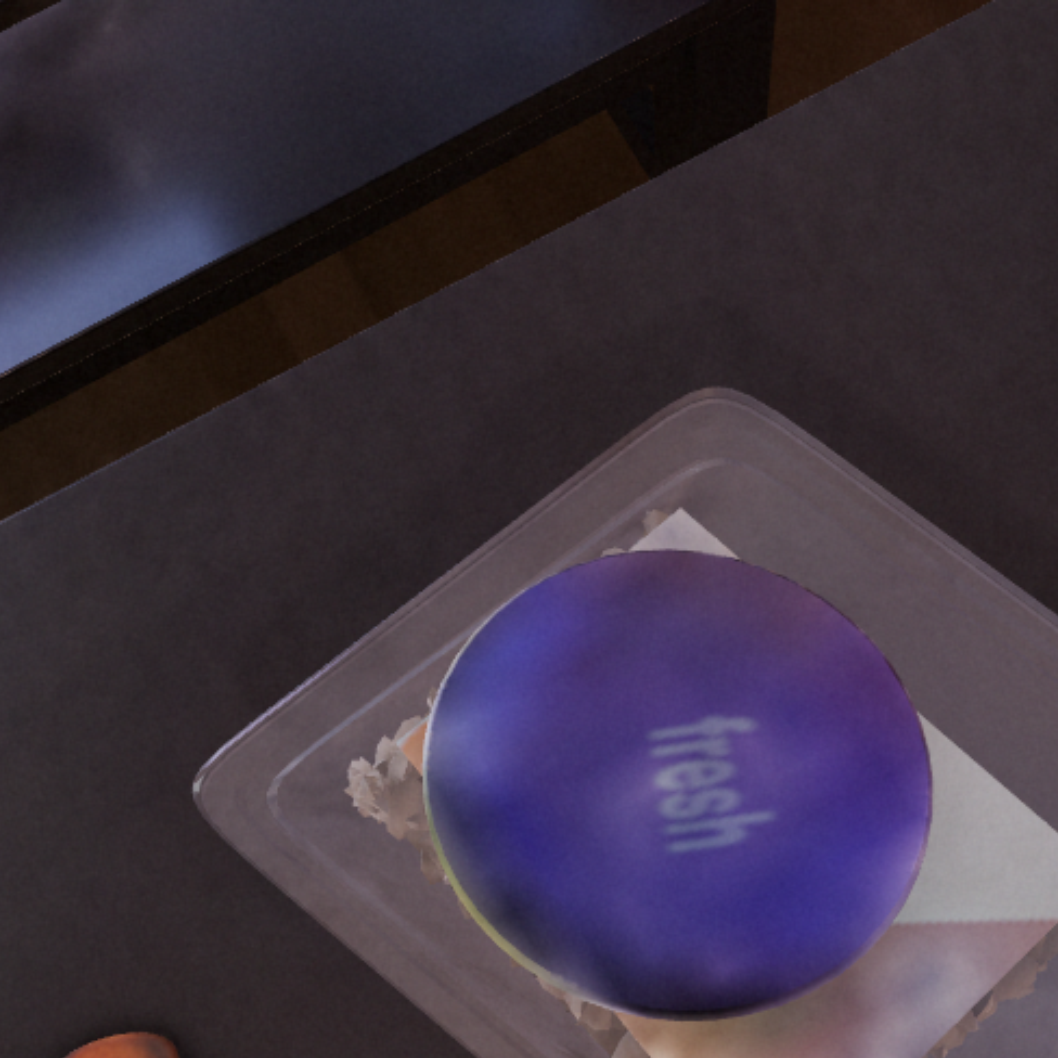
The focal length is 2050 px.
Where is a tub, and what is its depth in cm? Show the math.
Pixel: (675, 792)
Endpoints: (423, 784), (931, 784)
Size in pixels = 931 - 423 = 508 px
Physical size: about 9.6 cm
Distance = focal length * physical size / size in pixels = 2050 * 9.6 / 508 = 38.7 cm
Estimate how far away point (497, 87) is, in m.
0.914
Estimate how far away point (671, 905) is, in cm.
38.5
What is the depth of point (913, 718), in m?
0.390
